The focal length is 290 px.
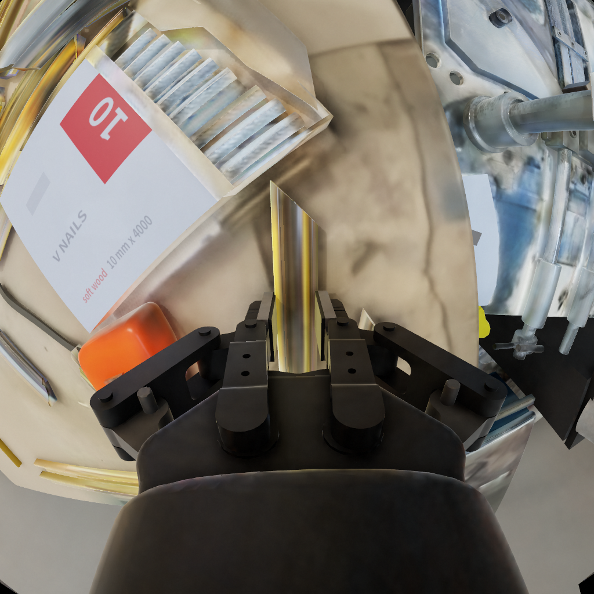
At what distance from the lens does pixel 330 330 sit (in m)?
0.110

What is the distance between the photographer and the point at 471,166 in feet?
0.568

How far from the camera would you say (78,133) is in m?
0.105

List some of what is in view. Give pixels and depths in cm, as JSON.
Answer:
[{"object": "white carton box", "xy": [169, 135], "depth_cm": 10.9}, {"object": "silver-blue molding offcut", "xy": [19, 364], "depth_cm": 19.1}, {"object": "long gold molding strip", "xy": [84, 474], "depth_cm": 25.3}]

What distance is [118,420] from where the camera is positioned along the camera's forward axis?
69 mm

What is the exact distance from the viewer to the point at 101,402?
6.9 cm

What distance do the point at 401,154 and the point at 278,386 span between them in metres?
0.139

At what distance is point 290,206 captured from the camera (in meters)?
0.136

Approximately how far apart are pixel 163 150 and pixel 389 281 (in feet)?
0.476

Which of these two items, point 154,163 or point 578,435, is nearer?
point 154,163

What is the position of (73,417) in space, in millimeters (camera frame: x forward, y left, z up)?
(226, 241, -130)

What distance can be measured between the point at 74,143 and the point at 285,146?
0.380 ft

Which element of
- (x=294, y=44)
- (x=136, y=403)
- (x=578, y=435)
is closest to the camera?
(x=136, y=403)

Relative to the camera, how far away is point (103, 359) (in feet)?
0.486

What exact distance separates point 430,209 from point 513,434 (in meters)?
0.384

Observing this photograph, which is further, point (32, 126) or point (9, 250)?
point (9, 250)

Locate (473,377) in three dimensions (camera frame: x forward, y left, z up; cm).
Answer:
(7.7, -5.6, -2.6)

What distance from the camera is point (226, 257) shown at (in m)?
0.165
